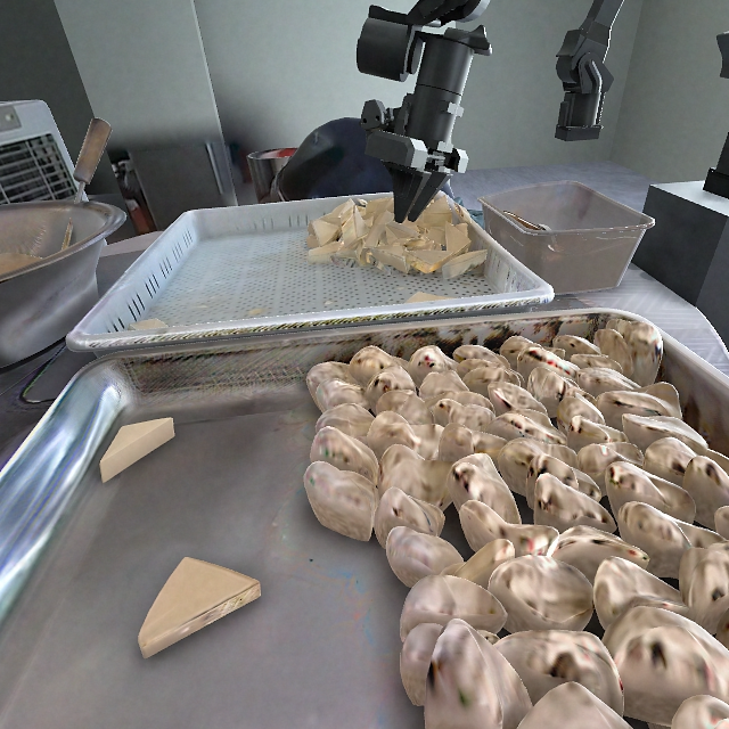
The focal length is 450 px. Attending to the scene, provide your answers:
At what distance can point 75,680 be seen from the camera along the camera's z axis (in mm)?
220

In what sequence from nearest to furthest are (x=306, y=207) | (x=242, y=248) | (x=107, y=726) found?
(x=107, y=726) → (x=242, y=248) → (x=306, y=207)

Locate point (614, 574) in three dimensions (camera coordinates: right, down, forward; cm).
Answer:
(11.6, 9.8, 20.9)

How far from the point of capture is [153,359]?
0.391 m

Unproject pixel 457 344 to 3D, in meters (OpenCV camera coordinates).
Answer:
(0.083, -0.018, 0.404)

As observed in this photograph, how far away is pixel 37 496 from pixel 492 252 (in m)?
0.507

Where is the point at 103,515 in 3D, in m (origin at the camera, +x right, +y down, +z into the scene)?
(-0.176, 0.102, 0.304)

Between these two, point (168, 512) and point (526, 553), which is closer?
point (526, 553)

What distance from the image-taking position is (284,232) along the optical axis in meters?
0.804

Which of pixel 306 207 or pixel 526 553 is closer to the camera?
pixel 526 553

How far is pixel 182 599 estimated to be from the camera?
233mm

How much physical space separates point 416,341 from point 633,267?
1.237 feet

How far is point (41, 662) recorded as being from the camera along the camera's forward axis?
228 mm

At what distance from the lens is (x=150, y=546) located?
0.281m

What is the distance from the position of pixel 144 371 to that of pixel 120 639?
0.219 metres

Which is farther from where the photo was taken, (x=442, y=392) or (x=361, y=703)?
(x=442, y=392)

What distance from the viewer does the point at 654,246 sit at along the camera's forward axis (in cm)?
55.4

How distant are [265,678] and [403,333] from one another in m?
0.268

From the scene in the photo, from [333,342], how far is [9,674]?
0.287 metres

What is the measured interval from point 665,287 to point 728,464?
1.048 feet

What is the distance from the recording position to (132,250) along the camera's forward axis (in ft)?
2.625

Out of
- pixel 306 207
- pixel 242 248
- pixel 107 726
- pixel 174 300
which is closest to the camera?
pixel 107 726

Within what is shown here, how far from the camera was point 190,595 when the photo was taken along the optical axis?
0.235m
